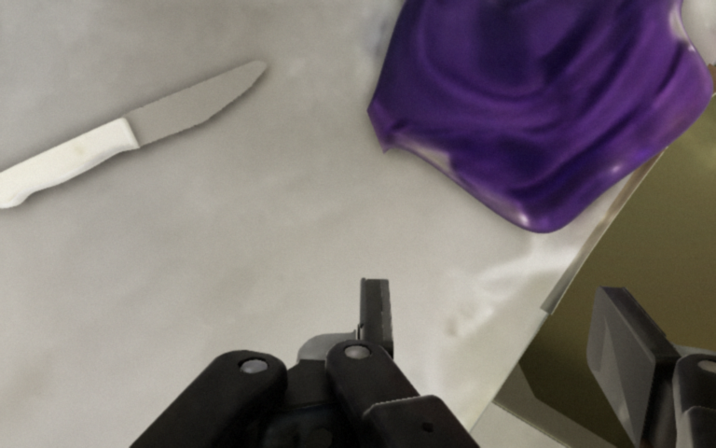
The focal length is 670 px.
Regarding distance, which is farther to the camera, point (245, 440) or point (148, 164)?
point (148, 164)

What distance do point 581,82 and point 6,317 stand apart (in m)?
0.351

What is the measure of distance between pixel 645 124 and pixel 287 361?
23.5cm

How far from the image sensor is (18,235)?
1.266 feet

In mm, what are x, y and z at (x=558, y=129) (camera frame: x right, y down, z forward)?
(105, -50, 352)

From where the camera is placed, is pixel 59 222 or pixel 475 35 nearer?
pixel 475 35

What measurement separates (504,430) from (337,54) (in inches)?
16.36

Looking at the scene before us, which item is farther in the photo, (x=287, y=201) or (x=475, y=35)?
(x=287, y=201)

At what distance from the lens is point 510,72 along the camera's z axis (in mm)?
351

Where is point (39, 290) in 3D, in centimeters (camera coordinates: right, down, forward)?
(-18.5, 3.9, 39.1)

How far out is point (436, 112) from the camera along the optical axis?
0.356m

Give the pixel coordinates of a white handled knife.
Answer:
(27, 172)

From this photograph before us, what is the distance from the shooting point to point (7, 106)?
373 millimetres

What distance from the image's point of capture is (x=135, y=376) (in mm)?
397

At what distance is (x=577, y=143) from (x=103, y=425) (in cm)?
31.8

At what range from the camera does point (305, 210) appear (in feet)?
1.227

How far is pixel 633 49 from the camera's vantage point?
0.343 metres

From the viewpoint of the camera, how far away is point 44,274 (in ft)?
1.276
